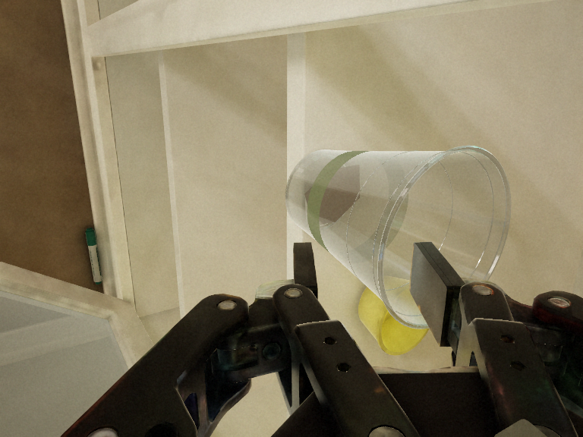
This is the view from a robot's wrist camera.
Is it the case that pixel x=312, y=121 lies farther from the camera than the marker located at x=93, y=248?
no
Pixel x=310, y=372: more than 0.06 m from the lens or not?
yes
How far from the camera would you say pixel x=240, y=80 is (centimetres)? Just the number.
53.8
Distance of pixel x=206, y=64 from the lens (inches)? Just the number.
20.1
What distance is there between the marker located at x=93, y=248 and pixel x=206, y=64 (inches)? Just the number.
21.2
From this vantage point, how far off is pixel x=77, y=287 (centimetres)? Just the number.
80.5
